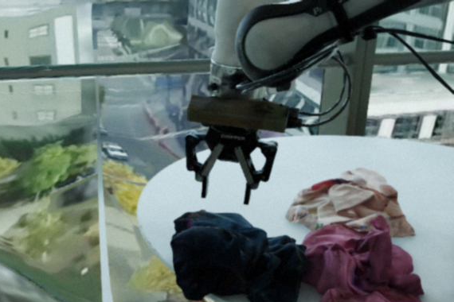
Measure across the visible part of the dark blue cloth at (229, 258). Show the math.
Actual size ≈ 21.0 cm
Edge pixels: (172, 251), (306, 269)
Size in the image = √((306 - 172)² + (269 - 251)²) = 135 px
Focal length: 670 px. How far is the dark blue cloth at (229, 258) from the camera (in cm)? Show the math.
Distance = focal length × actual size / size in the image = 670 × 21.0 / 135 = 104.2 cm
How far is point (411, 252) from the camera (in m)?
1.163
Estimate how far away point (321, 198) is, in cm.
129.0
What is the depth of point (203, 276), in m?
0.999
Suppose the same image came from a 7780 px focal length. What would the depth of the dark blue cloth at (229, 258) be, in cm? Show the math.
Distance = focal length × actual size / size in the image = 7780 × 21.0 / 135 = 1210.2 cm
